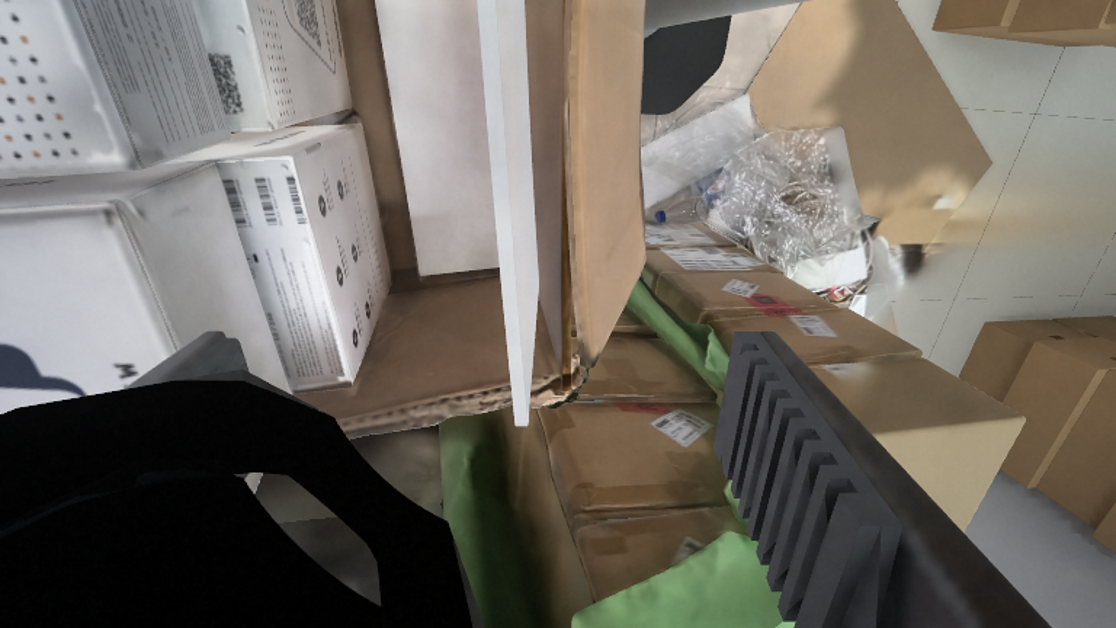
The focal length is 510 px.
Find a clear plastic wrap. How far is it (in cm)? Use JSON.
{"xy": [750, 202], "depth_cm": 125.1}
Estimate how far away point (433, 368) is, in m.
0.318
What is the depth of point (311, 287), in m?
0.253
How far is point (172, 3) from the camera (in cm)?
17.3
